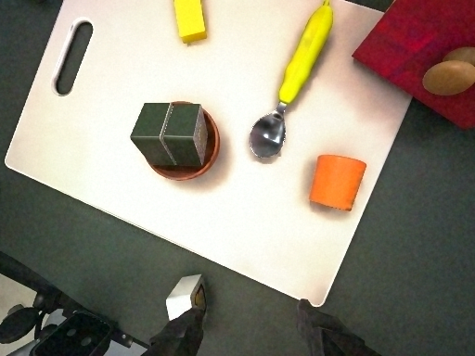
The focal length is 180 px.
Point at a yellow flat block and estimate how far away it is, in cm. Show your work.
Position in the image: (191, 19)
Edge pixels: (177, 22), (203, 17)
Size in pixels = √((203 - 177)² + (22 - 17)²) = 26 px
True size ≈ 2.6 cm
Depth = focal length × true size / size in pixels = 180 × 2.6 / 26 = 18.0 cm
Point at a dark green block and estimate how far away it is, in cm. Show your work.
Position in the image: (146, 129)
Edge pixels: (149, 102), (154, 164)
Size in pixels = √((154 - 149)² + (164 - 102)²) = 62 px
True size ≈ 4.8 cm
Depth = focal length × true size / size in pixels = 180 × 4.8 / 62 = 13.9 cm
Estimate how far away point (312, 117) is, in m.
0.17
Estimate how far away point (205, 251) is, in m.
0.18
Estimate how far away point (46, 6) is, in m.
0.20
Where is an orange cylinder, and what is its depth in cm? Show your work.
Position in the image: (344, 187)
Edge pixels: (330, 206), (343, 156)
Size in pixels = √((343 - 330)² + (206 - 156)²) = 52 px
True size ≈ 3.8 cm
Depth = focal length × true size / size in pixels = 180 × 3.8 / 52 = 13.2 cm
